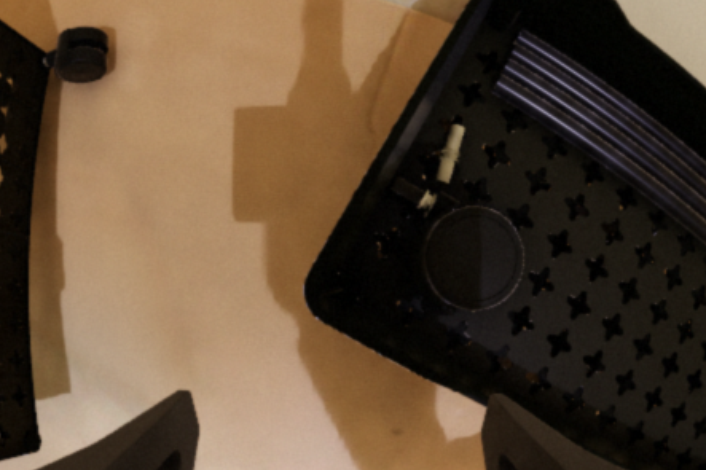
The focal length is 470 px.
### Is the surface at 499,217 leftward or rightward of the gripper?
right

### What is the forward (approach-axis) distance from the jaw tips to the crate @ 582,35? (Unit: centimeters)
15.1

### What translation of the gripper, in its own frame, lands the fingertips on the surface at 695,217? (Unit: centimeters) Use signs: + is right and down and forward.
[19.7, -0.8, 12.0]

### the move, not forward, that aims the claw at the crate @ 582,35? (Unit: centimeters) Use signs: + is right and down.
[12.4, -9.7]

